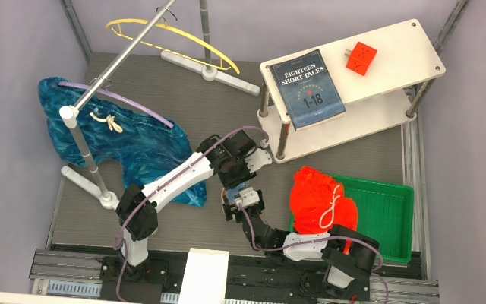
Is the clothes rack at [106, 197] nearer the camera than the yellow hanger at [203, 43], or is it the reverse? the yellow hanger
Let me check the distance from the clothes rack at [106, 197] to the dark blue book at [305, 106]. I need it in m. Straight line: 0.69 m.
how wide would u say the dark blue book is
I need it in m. Looks like 0.15 m.
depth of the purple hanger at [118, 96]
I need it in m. About 1.39 m.
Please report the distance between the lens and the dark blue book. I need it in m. 1.51 m.
